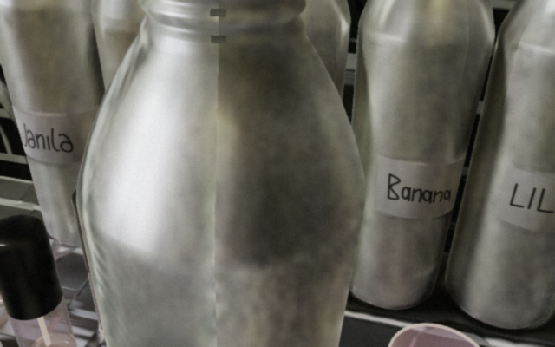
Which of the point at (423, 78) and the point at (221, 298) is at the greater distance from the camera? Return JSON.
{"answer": "point at (423, 78)"}
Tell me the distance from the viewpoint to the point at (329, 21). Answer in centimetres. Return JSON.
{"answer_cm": 21.4}
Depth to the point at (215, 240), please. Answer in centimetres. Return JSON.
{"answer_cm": 8.2}
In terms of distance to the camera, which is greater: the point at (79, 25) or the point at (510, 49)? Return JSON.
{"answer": "point at (79, 25)"}
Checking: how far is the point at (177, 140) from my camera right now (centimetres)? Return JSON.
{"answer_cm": 8.1}
